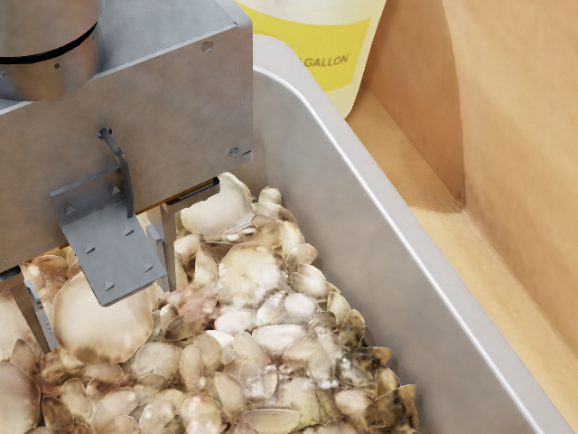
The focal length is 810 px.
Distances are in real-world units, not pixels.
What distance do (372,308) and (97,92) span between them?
20.9 cm

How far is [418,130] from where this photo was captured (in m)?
0.681

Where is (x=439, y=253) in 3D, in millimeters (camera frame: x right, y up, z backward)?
(73, -18, -394)

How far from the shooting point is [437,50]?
63.9 centimetres

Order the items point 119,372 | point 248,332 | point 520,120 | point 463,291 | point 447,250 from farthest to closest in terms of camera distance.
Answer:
point 447,250 > point 520,120 > point 248,332 > point 119,372 > point 463,291

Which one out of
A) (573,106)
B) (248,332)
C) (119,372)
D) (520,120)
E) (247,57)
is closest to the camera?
(247,57)

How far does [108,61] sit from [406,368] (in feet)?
0.722

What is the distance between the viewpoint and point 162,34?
28.3 centimetres

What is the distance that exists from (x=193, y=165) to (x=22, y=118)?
8.1cm

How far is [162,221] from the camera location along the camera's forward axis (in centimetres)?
36.0

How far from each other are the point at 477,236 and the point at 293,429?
0.906ft

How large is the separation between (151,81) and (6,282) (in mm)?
101

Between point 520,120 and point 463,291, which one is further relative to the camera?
point 520,120

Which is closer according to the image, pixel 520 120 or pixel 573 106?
pixel 573 106

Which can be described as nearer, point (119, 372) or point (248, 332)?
point (119, 372)

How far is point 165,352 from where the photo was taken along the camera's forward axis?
0.413m

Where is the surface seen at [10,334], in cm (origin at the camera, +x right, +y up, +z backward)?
(-14.7, -6.2, -42.7)

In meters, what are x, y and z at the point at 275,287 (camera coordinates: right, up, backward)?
(-0.008, -0.040, -0.450)

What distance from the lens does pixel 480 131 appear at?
1.998ft

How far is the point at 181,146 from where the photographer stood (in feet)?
1.032

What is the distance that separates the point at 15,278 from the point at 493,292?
14.65 inches

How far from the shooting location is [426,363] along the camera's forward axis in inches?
15.38

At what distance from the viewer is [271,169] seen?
504 millimetres
